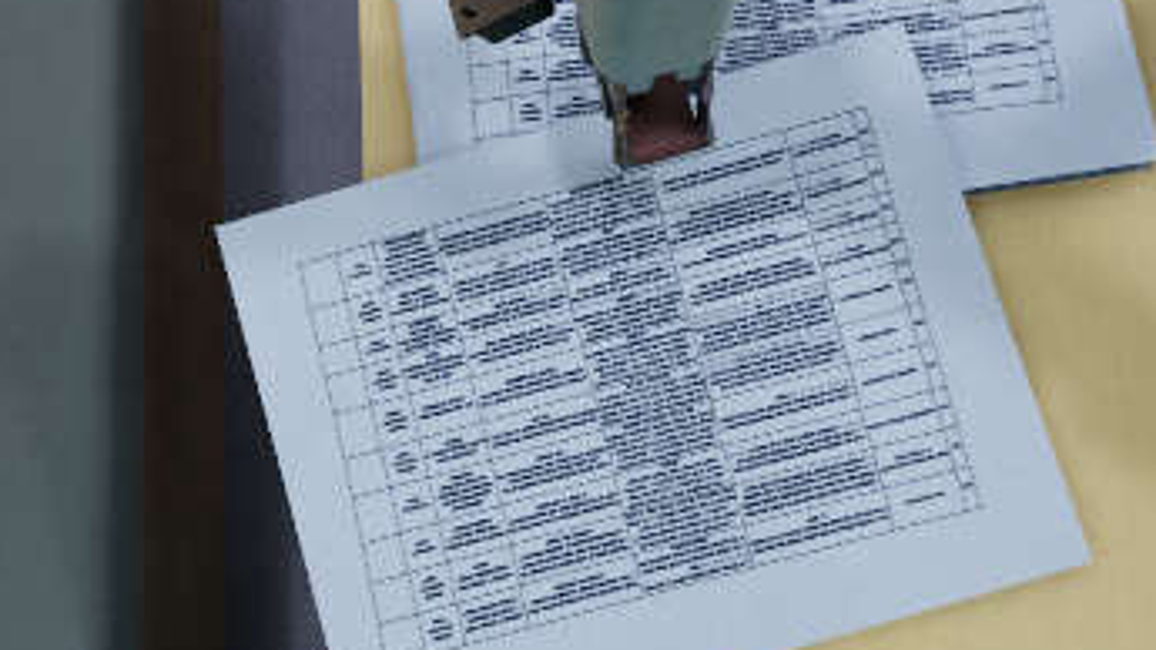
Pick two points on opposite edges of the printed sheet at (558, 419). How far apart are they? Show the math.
True size ≈ 27.9 cm
Edge pixels: (288, 499), (994, 292)
Size in pixels = sqrt((994 - 288)^2 + (499 - 292)^2) = 736 px
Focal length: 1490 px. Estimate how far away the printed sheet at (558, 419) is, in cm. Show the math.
Distance from the camera = focal length * true size / size in pixels = 1490 * 27.9 / 736 = 56.5 cm
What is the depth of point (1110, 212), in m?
0.58
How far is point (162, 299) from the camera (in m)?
1.17
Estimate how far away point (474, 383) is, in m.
0.57
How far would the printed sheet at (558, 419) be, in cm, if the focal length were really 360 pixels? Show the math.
Distance from the camera = focal length * true size / size in pixels = 360 * 27.9 / 736 = 13.6 cm
